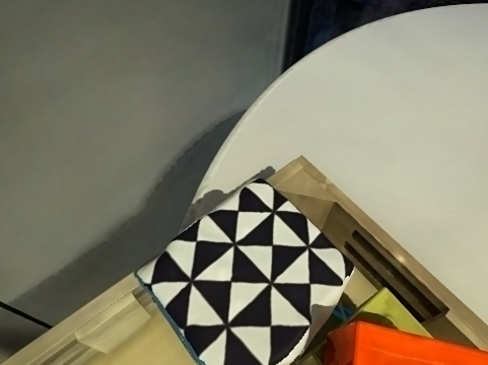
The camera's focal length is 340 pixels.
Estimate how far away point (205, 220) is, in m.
0.175
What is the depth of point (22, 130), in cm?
44.3
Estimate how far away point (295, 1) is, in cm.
98.7
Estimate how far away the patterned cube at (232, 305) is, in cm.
15.2
